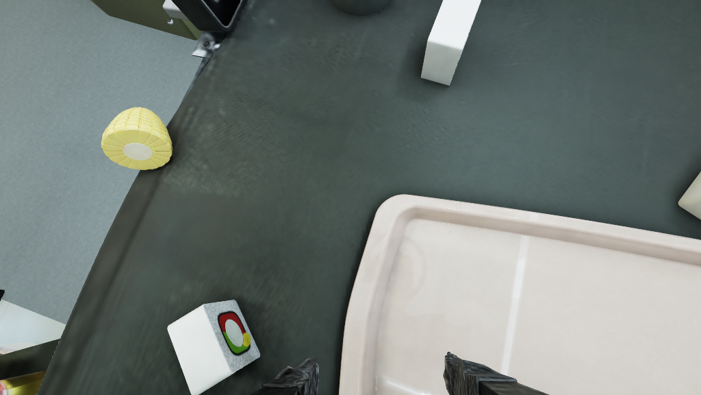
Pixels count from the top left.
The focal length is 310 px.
[INFO] TCP-closest the small white block seen at (445, 48) or the white block seen at (210, 340): white block
[INFO] point (408, 8) approach depth from fingertips (inches): 5.6
[INFO] the yellow corn seen at (152, 140) approach depth from fingertips (inches): 3.5
